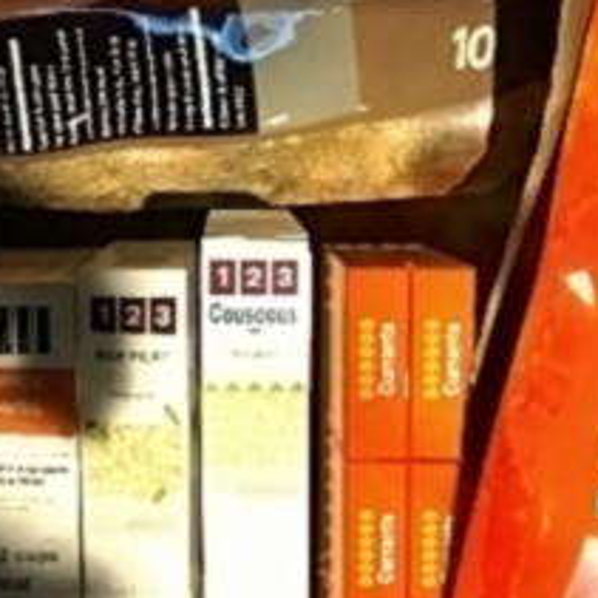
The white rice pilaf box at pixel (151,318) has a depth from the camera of 0.255 m.
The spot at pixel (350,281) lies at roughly 0.279 m from the camera.
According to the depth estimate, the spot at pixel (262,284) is 0.257 m from the camera.
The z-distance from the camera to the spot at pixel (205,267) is 0.255 m.
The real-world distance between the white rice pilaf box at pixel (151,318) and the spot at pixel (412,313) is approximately 0.073 m.
